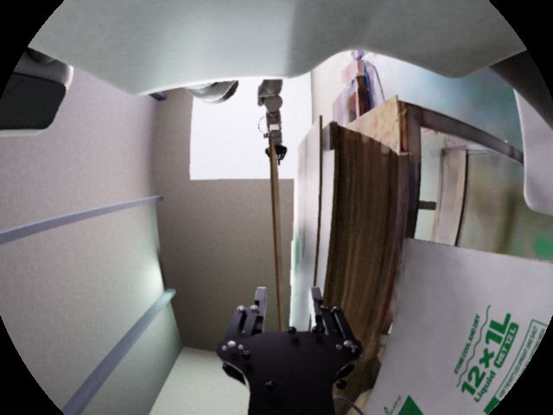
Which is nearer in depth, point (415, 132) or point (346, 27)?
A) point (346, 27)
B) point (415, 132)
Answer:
A
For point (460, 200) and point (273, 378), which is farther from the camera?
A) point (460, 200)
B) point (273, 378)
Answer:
A
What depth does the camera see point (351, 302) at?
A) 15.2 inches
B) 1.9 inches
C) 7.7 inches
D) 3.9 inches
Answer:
A
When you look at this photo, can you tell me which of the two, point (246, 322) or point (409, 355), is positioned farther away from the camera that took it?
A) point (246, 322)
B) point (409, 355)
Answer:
B
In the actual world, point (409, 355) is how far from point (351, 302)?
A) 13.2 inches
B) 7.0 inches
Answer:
B
